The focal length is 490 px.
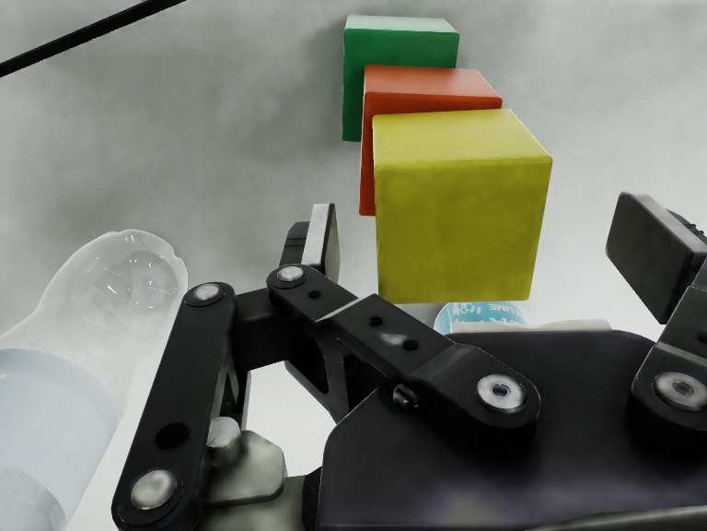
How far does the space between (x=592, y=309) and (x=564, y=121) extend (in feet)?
0.467

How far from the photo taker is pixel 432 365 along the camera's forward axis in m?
0.079

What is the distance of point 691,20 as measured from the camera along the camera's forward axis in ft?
0.817

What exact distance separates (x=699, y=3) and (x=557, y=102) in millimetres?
77

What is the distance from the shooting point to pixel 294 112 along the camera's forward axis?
279mm

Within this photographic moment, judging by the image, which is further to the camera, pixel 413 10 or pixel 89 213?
pixel 89 213

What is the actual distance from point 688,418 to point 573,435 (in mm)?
15

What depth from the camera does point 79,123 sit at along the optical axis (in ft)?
0.936

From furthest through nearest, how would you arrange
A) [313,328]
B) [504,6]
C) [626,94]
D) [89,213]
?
[89,213], [626,94], [504,6], [313,328]

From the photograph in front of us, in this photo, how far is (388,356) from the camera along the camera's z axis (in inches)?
3.24

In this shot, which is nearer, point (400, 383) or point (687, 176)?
point (400, 383)

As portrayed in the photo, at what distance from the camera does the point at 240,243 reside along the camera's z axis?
0.327 meters

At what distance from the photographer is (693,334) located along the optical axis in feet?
0.272

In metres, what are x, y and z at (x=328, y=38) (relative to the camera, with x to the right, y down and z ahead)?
(-0.013, -0.118, 0.258)

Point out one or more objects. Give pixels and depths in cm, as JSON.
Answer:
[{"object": "yellow cube", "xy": [457, 165], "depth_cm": 13.7}, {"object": "green cube", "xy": [380, 47], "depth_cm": 21.3}, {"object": "red cube", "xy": [420, 94], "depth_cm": 17.6}]

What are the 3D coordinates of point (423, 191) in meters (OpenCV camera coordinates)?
(0.020, -0.021, 0.141)

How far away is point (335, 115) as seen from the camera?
279 mm

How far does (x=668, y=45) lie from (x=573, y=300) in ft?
0.544
